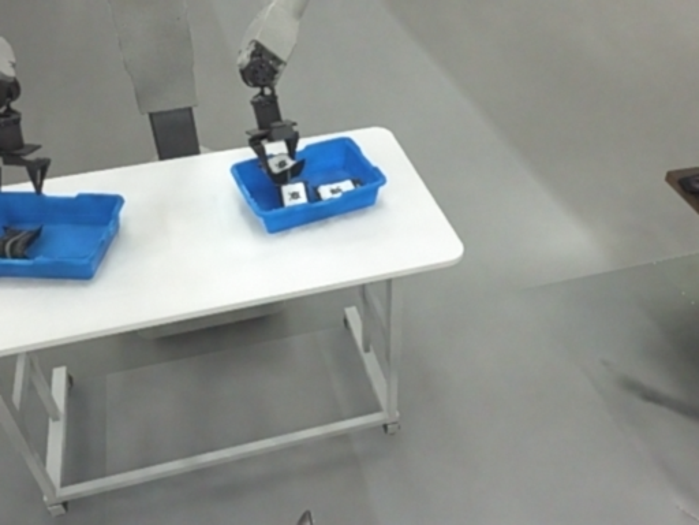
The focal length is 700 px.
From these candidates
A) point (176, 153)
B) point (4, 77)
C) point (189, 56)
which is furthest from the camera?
point (176, 153)

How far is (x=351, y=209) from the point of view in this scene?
164.5 cm

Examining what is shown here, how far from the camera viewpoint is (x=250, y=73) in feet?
4.842

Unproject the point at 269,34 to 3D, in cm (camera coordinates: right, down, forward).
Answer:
(-17.2, -48.8, 150.5)

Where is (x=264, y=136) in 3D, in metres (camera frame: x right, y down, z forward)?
(-0.191, -0.283, 1.568)

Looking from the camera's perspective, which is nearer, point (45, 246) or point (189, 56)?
point (45, 246)

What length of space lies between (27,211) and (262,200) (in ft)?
1.784

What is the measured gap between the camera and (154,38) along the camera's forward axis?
1813 millimetres

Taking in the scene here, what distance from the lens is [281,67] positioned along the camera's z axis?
152.8cm

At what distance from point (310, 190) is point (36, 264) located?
64.3cm

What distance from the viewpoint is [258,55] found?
59.70 inches

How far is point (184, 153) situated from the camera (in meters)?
2.059

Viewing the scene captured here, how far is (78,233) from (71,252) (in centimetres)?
7.0

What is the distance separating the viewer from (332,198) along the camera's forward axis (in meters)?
1.582

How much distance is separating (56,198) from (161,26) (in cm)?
53.1

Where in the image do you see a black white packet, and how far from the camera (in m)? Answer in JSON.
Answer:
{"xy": [284, 168], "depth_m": 1.543}

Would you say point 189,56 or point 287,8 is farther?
point 189,56

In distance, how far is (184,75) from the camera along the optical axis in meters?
1.895
